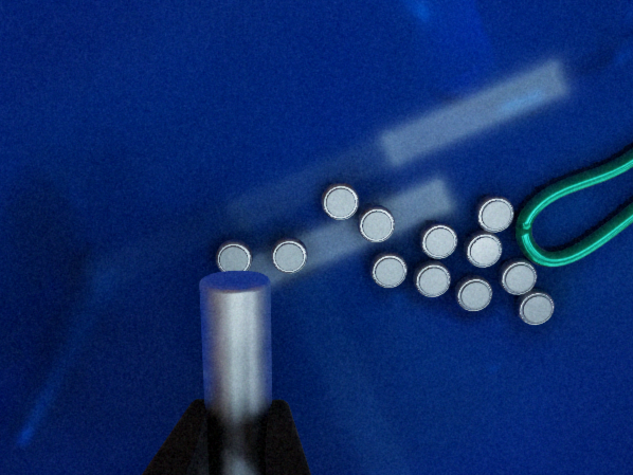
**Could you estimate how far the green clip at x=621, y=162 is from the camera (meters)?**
0.159 m

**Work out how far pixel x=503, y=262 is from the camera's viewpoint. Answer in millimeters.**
170 mm

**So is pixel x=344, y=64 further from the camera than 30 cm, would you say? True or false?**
false

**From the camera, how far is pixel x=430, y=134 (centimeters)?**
16.1 cm

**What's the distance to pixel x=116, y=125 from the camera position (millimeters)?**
158 mm

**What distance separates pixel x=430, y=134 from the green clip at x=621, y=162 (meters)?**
0.047 m

